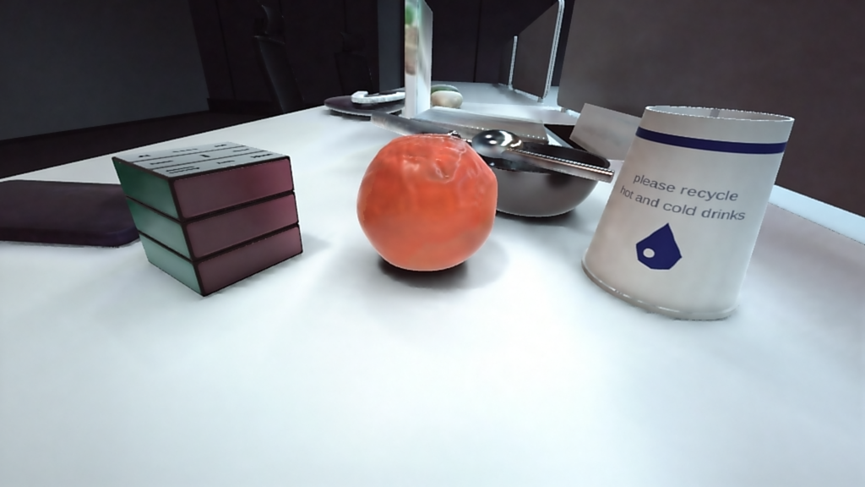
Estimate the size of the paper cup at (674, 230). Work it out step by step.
True size ≈ 11.0 cm
Edge pixels: (651, 311), (711, 108)
Size in the image = √((711 - 651)² + (311 - 108)²) = 212 px
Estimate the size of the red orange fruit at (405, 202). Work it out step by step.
True size ≈ 6.8 cm
Edge pixels: (356, 202), (496, 202)
Size in the image = 496 - 356 = 140 px
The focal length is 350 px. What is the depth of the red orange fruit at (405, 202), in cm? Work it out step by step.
Depth = focal length · true size / size in the image = 350 · 6.8 / 140 = 17.0 cm
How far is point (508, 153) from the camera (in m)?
0.250
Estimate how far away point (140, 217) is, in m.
0.174
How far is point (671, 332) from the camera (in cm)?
15.7
